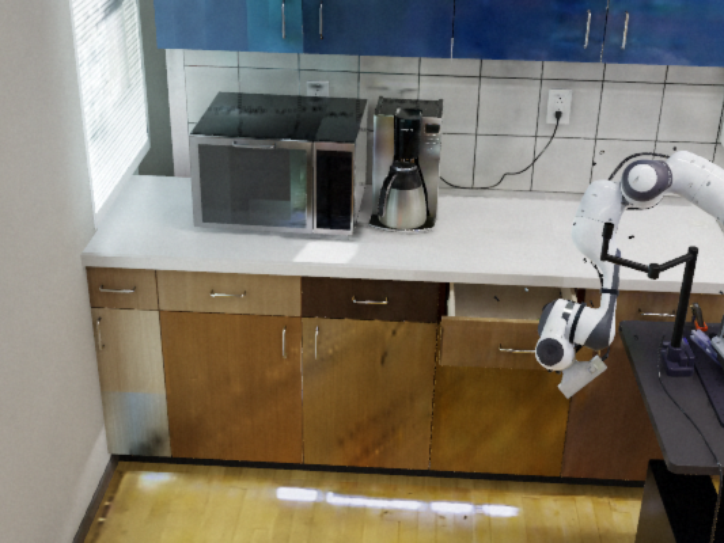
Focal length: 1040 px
Question: Quick check: how far is the microwave at 276,183 from the cabinet door at 220,412 (m)?
Answer: 0.79

Question: Depth to the microwave at 276,183, please. [m]
Answer: 3.17

Question: From the coffee maker at 420,132, how far is pixel 175,433 (m)?
Answer: 1.28

Question: What's the depth to pixel 175,433 (m)?
Answer: 3.46

Question: Please compare pixel 33,444 and pixel 621,126 and say which is nearer to the camera.
Answer: pixel 33,444

Question: How far does pixel 626,234 sit from pixel 705,291 (m)?
Answer: 0.36

Question: Distance of pixel 621,126 relative to pixel 279,325 (m)?
Answer: 1.33

Question: Depth to the cabinet door at 220,412, please. [m]
Answer: 3.41

